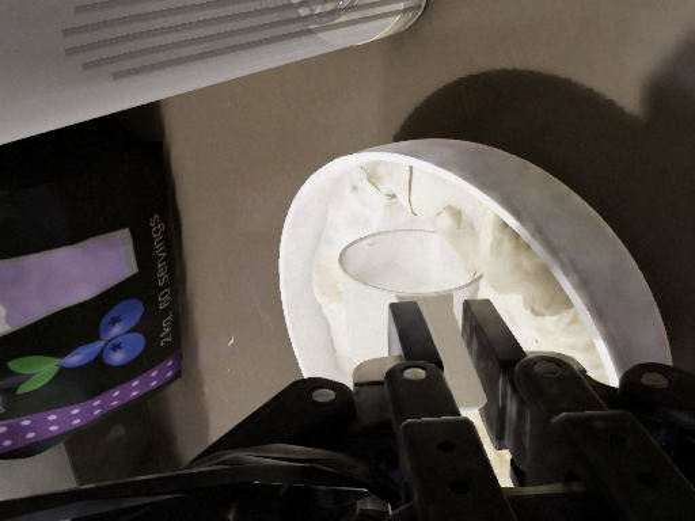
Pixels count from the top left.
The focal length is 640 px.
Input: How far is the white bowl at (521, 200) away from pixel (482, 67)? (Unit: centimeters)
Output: 9.0
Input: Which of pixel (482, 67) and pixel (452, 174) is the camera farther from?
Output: pixel (482, 67)
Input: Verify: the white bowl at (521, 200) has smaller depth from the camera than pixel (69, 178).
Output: yes
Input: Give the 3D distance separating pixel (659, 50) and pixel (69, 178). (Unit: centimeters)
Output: 37.8
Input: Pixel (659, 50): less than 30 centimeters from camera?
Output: yes
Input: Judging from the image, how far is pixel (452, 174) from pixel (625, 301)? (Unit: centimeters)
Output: 5.9
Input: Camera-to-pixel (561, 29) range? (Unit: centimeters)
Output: 21.7
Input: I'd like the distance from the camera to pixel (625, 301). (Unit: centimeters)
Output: 17.4
